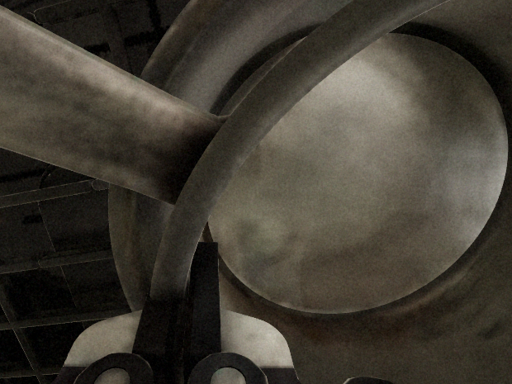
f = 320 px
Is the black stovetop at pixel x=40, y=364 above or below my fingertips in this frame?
In the frame, the black stovetop at pixel x=40, y=364 is below the fingertips.
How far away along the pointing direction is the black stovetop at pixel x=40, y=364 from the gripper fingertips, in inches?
4.7 inches in the pointing direction.
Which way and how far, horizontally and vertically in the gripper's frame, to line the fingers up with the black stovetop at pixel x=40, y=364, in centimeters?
Move the gripper 14.4 centimeters left and 18.7 centimeters down.
